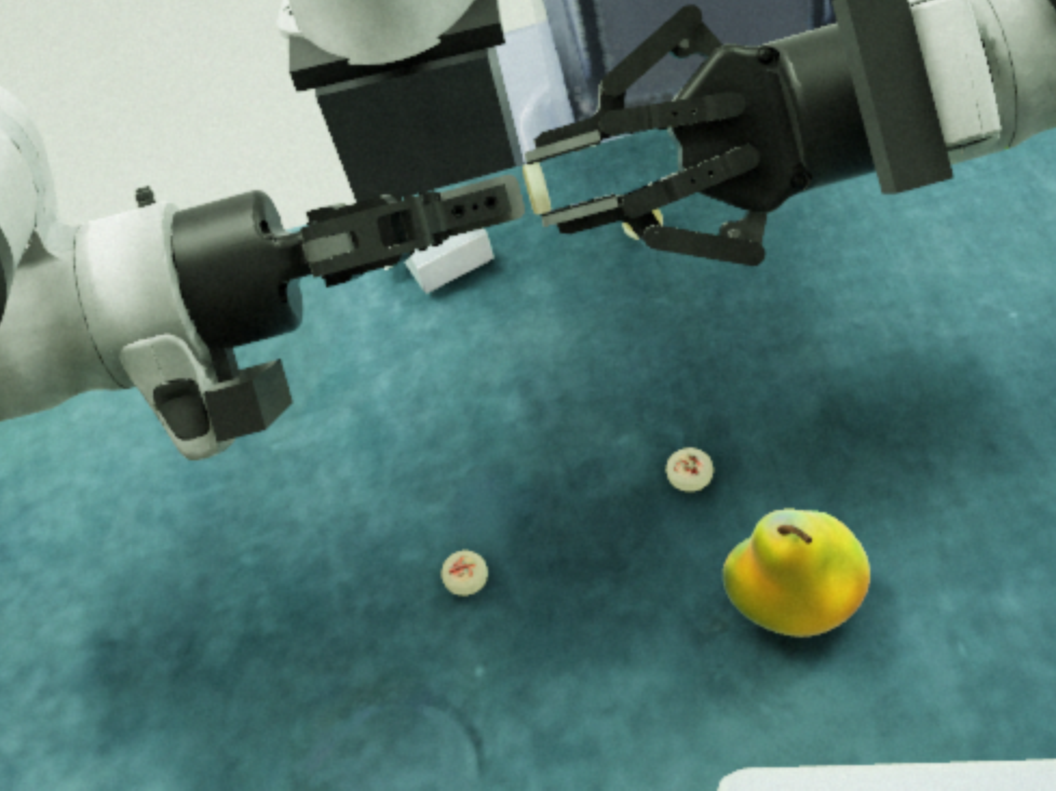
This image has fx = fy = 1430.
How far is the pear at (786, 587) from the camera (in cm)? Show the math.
Actual size ~ 6.8 cm
Opposite edges: (753, 621), (847, 527)
Size in the image = sqrt((847 - 753)**2 + (621 - 527)**2) = 133 px
Distance from the camera = focal length * actual size / size in the image = 1430 * 6.8 / 133 = 73.1 cm
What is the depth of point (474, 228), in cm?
68.7
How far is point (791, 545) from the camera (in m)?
0.695
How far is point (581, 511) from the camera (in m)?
0.837
